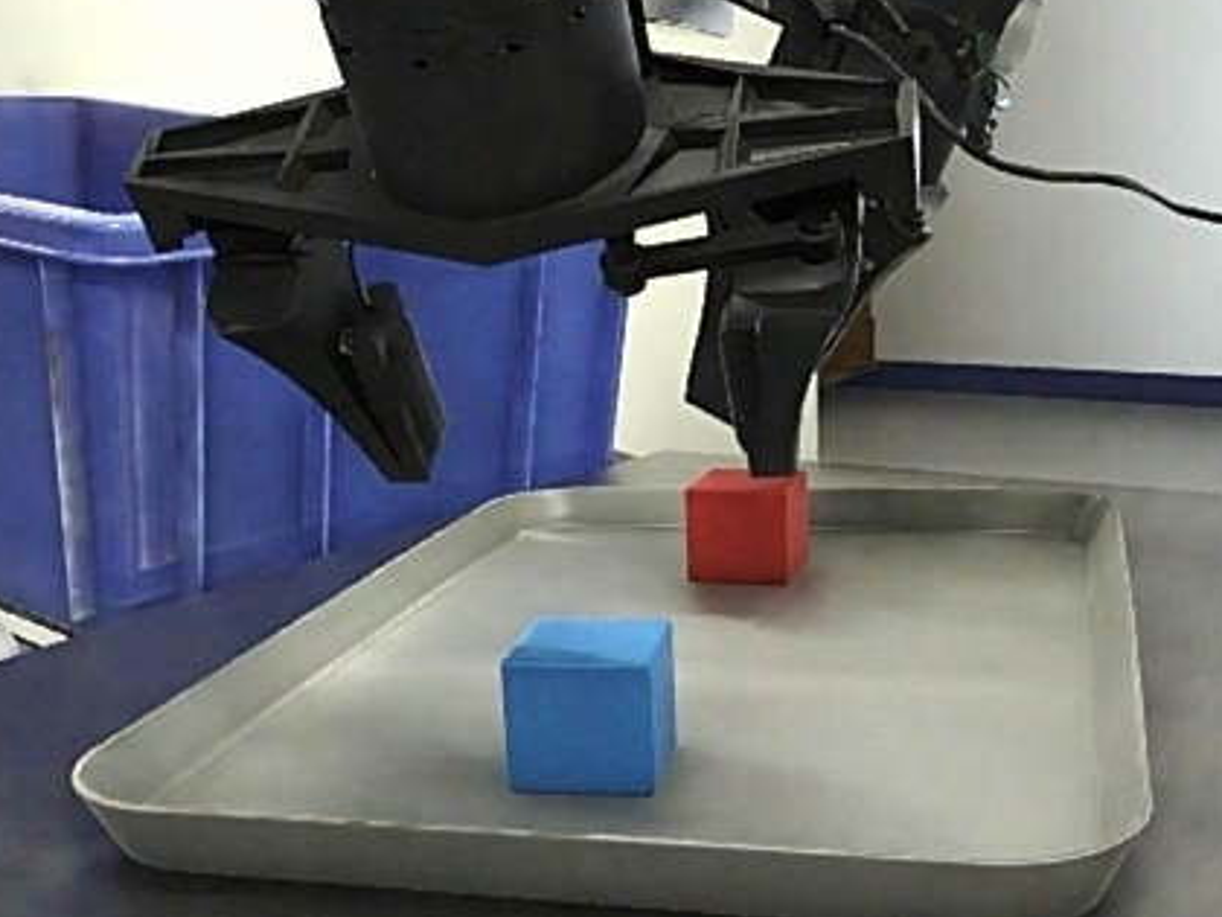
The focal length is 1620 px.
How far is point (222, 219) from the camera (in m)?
0.34
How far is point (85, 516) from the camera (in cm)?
61.4
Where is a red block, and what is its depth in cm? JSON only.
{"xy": [723, 525], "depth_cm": 58.2}
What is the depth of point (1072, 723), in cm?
43.9
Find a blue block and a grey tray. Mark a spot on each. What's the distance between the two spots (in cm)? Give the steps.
Blue block: at (574, 735), depth ≈ 39.7 cm
Grey tray: at (996, 761), depth ≈ 41.4 cm
Difference across the image ≈ 10.7 cm
Depth difference = 41.4 - 39.7 = 1.7 cm
Total distance = √(difference across the image² + depth difference²) = √(10.7² + 1.7²) = 10.8 cm
